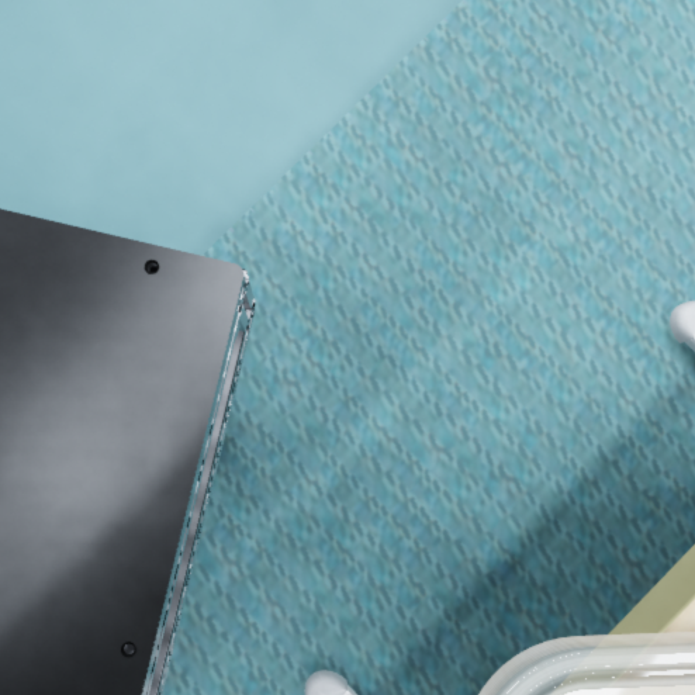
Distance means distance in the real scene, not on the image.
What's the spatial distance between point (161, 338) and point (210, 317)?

~3 cm

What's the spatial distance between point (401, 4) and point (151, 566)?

~75 cm

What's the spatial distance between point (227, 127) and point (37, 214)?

~25 cm

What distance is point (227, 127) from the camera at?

~86 cm

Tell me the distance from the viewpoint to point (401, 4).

~90 cm

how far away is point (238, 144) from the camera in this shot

~86 cm

